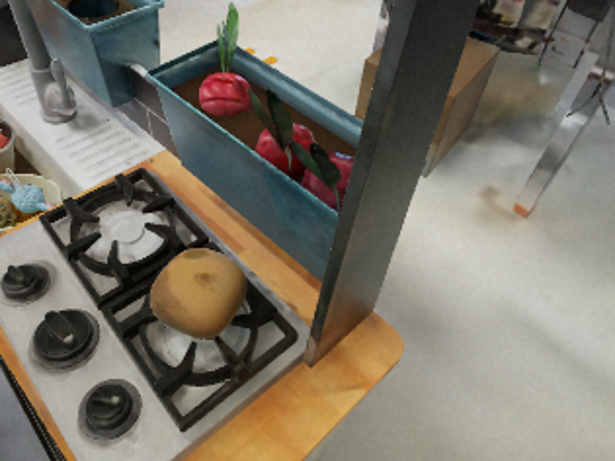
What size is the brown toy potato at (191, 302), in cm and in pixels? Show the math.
Real size ≈ 7.5 cm
Edge pixels: (174, 330), (224, 254)
Size in the image = √((224 - 174)² + (330 - 254)²) = 91 px
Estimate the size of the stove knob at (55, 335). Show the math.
Real size ≈ 5.0 cm
Edge pixels: (35, 335), (93, 335)
Size in the image = 93 - 35 = 58 px
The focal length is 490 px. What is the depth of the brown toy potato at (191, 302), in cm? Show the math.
Distance = focal length · real size / size in the image = 490 · 7.5 / 91 = 40.4 cm
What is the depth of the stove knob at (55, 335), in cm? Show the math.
Distance = focal length · real size / size in the image = 490 · 5.0 / 58 = 42.2 cm
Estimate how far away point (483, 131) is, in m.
1.64
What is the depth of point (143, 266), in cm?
48.6
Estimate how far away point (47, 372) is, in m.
0.42
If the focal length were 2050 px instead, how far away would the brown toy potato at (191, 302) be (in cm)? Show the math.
Distance = focal length · real size / size in the image = 2050 · 7.5 / 91 = 169.0 cm
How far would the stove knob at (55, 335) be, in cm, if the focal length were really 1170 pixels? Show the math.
Distance = focal length · real size / size in the image = 1170 · 5.0 / 58 = 100.9 cm
